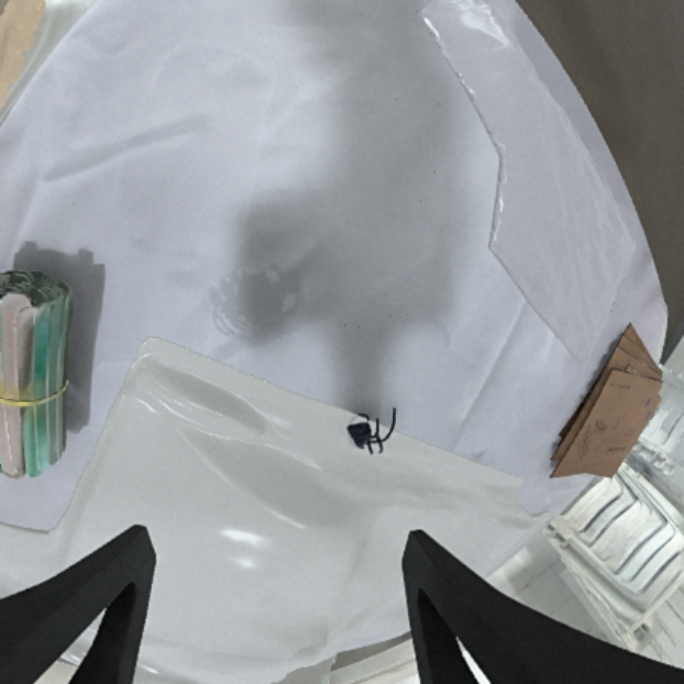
Q: Q: in the end effector's frame, how should the end effector translate to align with the clear plastic bag at pixel column 583, row 269? [centimeters]
A: right: 22.0 cm, up: 4.8 cm
Q: Need the left-right offset of the kraft envelope at pixel column 630, row 410 wrt the fingertips. [centimeters]
A: right: 38.0 cm
Q: right shift needed to reach the spot at pixel column 631, row 361? (yes/no)
A: yes
